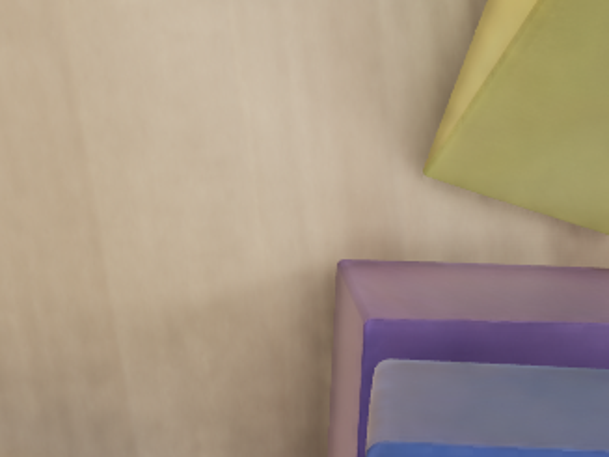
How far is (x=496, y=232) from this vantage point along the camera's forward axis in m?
0.22

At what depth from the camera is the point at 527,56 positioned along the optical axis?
18.7 centimetres

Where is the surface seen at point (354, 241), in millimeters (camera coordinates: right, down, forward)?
(9, 2, 220)

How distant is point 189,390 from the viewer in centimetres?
22.4

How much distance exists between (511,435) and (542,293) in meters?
0.08

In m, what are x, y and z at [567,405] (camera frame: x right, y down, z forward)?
(0.030, 0.020, 0.141)

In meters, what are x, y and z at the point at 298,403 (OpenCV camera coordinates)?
(-0.001, 0.032, 0.226)

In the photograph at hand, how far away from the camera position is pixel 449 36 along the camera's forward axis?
0.702 feet

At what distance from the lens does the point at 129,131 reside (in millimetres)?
213

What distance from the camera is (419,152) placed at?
0.715ft

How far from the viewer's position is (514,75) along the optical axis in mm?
191

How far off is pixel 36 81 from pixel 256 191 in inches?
1.56

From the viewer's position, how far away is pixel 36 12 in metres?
0.21

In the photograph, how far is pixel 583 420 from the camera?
0.14m
